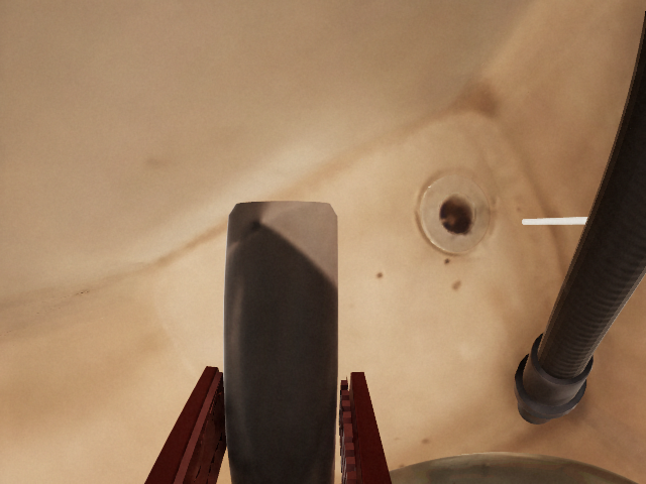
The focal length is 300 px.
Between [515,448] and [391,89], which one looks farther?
[515,448]

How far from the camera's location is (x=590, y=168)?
4.26 inches

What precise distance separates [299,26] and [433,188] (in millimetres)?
137

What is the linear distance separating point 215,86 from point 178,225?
9.3 cm

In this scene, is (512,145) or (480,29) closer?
(480,29)

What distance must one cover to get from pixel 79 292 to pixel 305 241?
0.495 feet

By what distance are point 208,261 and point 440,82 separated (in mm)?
171

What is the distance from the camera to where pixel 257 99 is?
8.7 centimetres

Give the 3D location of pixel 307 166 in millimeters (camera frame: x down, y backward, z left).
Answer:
(-42, -163, 9)

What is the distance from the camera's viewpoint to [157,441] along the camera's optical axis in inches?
5.72

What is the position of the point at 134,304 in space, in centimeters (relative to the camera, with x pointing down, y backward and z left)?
(4.2, -17.5, 12.9)

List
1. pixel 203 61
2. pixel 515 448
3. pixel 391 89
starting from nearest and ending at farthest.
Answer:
pixel 203 61
pixel 391 89
pixel 515 448

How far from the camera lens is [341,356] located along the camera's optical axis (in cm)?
19.1

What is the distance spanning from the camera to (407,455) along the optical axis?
0.639 feet

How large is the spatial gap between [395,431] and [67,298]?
0.790 feet

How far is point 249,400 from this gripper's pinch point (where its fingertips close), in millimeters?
19

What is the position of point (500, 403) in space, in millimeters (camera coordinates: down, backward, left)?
(132, -192, -145)

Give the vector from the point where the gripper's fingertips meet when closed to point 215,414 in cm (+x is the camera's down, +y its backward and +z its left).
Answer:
(-0.1, 1.5, 1.8)

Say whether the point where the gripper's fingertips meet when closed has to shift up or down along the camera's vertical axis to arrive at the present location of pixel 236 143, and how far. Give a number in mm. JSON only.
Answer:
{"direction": "up", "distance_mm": 85}

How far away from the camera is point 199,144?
0.306ft

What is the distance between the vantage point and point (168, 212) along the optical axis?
12.5 cm

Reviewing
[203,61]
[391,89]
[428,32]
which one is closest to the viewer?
[203,61]

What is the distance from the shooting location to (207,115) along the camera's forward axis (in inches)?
3.21

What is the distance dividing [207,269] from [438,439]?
0.219 meters

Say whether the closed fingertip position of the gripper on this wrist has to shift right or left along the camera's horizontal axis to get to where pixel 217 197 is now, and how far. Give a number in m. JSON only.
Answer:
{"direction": "left", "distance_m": 0.040}

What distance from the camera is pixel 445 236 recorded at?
0.179 meters

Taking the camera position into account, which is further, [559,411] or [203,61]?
[559,411]
